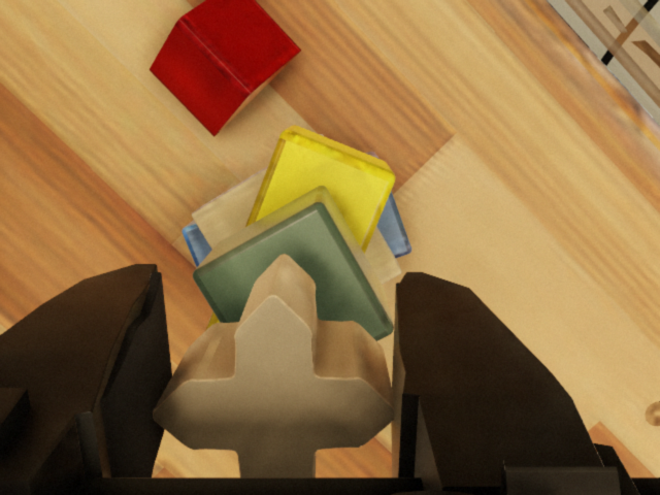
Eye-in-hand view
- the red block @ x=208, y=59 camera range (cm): 20.3
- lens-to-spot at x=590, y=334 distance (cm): 23.9
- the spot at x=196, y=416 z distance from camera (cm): 9.6
